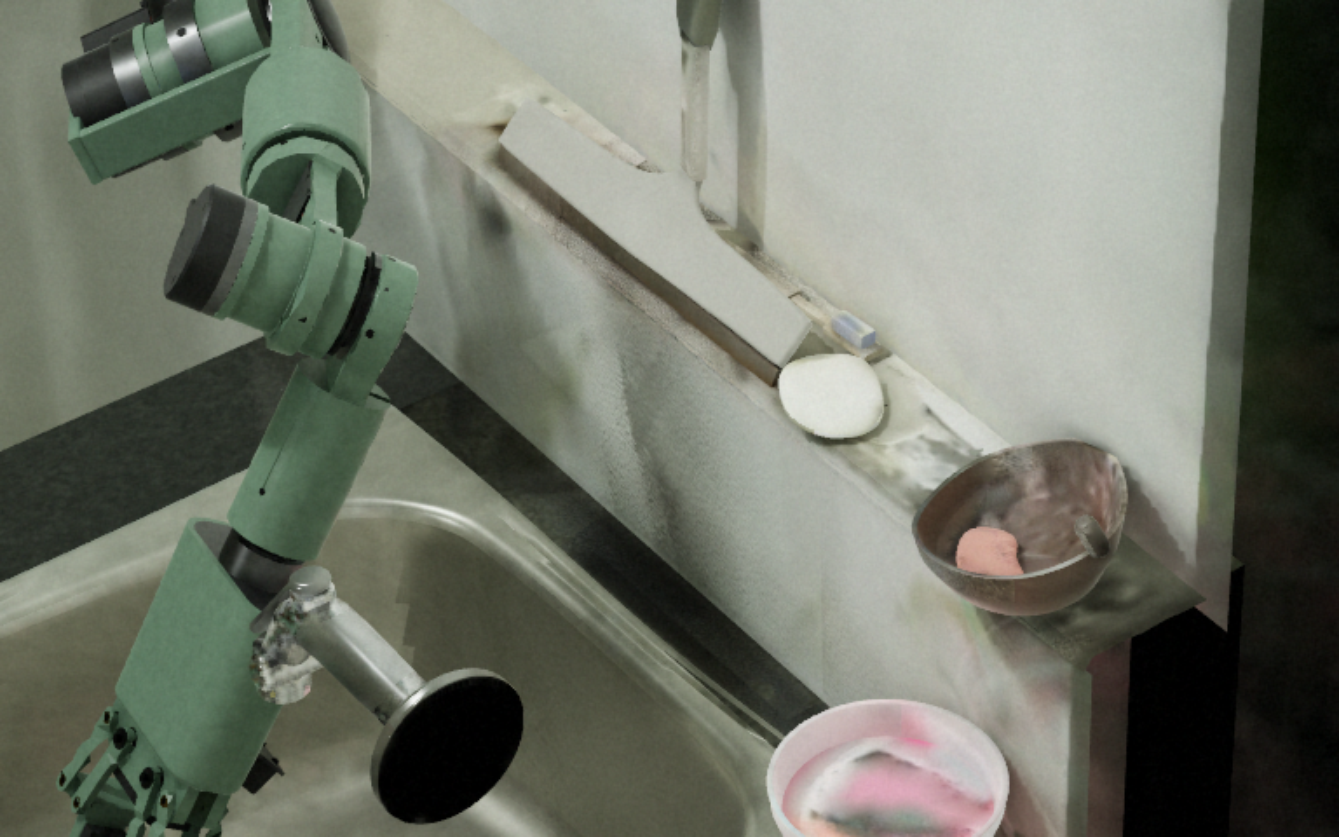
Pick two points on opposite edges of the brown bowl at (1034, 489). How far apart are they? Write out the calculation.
Physical size ≈ 9.8 cm
Edge pixels: (925, 564), (1127, 497)
Size in pixels = √((1127 − 925)² + (564 − 497)²) = 213 px
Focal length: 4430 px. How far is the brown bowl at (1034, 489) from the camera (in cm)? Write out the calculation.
Distance = focal length × physical size / size in pixels = 4430 × 9.8 / 213 = 203.8 cm
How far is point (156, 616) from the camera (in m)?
2.076
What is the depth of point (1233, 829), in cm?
220.0
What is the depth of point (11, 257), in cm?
310.5
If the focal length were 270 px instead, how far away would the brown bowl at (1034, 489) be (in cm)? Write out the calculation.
Distance = focal length × physical size / size in pixels = 270 × 9.8 / 213 = 12.4 cm
